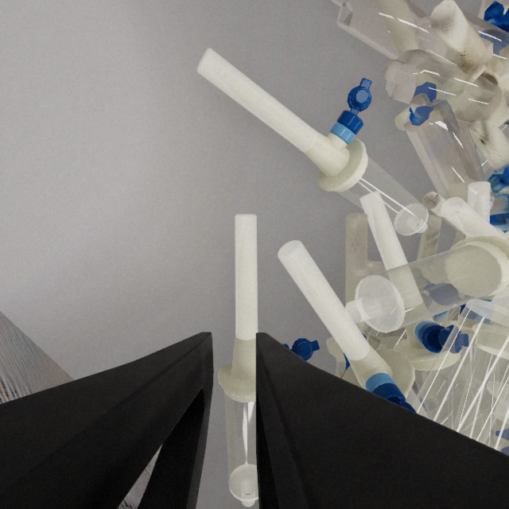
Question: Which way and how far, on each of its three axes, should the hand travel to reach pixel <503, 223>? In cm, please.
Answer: right 10.7 cm, up 2.6 cm, forward 5.4 cm

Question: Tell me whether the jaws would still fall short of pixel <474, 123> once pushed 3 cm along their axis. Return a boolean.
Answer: true

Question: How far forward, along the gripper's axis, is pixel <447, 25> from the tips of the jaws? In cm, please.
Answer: 2.1 cm

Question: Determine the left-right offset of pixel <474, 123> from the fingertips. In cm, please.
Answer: right 8.4 cm

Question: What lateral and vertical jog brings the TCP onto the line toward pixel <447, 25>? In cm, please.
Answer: right 5.5 cm, up 8.3 cm

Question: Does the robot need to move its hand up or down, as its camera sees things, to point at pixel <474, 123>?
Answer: up

